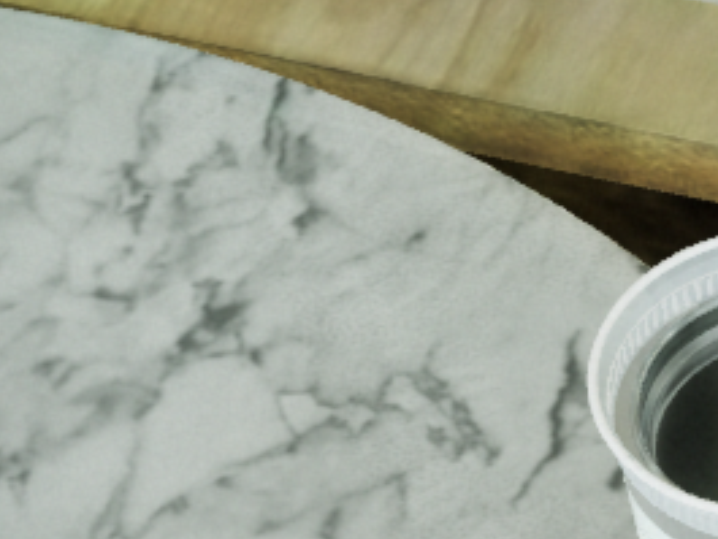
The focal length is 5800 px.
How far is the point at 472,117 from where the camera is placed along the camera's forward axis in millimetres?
2062

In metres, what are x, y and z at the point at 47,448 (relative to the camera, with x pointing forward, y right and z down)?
(1.919, -0.103, 0.059)

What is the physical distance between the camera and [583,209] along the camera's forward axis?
6.850ft

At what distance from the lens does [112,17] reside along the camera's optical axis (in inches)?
82.75

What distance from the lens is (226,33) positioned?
2.09m

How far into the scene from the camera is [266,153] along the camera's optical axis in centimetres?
200.3

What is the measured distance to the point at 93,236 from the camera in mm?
1985

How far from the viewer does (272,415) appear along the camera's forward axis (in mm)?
1917

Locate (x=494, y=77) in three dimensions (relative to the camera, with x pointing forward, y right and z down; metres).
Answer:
(2.059, 0.048, -0.068)

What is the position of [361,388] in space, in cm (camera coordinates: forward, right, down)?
(192.1, 0.1, 3.9)

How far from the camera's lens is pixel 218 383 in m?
1.93

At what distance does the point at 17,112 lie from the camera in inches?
79.99
